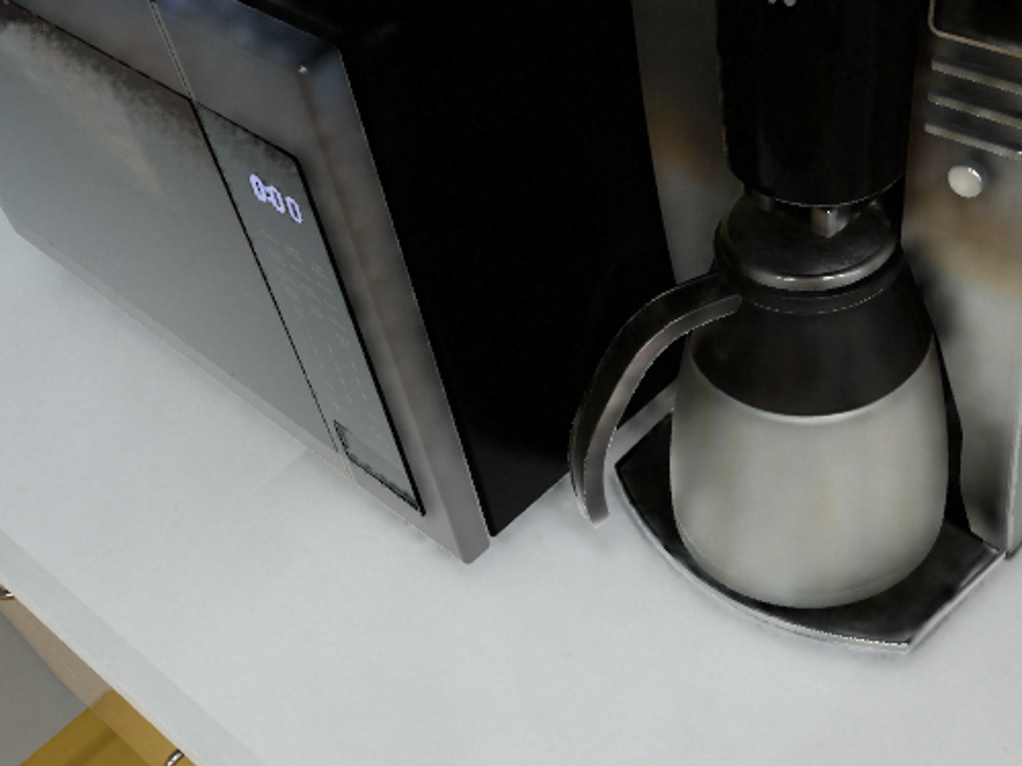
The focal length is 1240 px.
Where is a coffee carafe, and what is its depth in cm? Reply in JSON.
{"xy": [828, 381], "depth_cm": 55.4}
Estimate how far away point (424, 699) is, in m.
0.659
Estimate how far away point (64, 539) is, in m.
0.763
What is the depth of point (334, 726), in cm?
65.5
